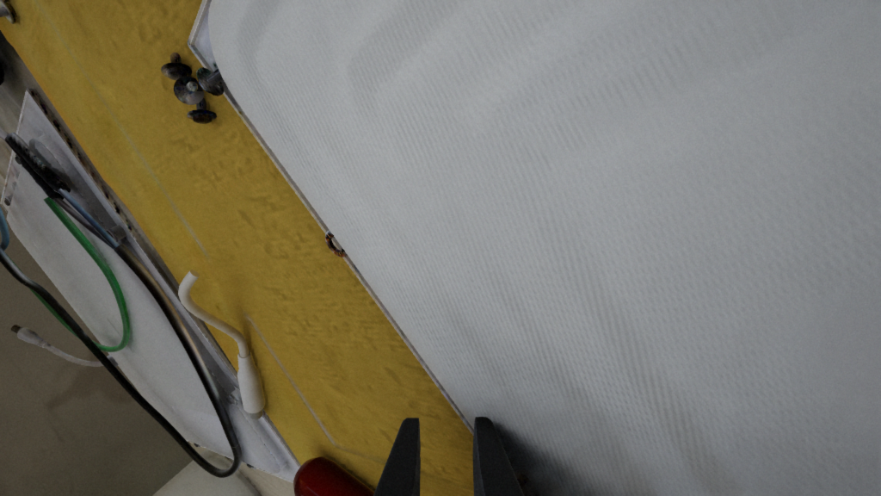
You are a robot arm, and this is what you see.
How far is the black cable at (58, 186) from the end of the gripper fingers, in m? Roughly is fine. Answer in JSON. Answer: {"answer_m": 0.20}
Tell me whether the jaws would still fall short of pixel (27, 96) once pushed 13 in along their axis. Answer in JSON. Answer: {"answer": false}
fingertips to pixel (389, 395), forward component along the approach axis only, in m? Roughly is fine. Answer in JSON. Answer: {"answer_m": 0.03}
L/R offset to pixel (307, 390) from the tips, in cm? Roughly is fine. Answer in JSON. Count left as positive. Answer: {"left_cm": 5}
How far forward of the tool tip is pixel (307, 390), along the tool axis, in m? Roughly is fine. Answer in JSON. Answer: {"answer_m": 0.06}
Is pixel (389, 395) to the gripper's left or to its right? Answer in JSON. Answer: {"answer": "left"}
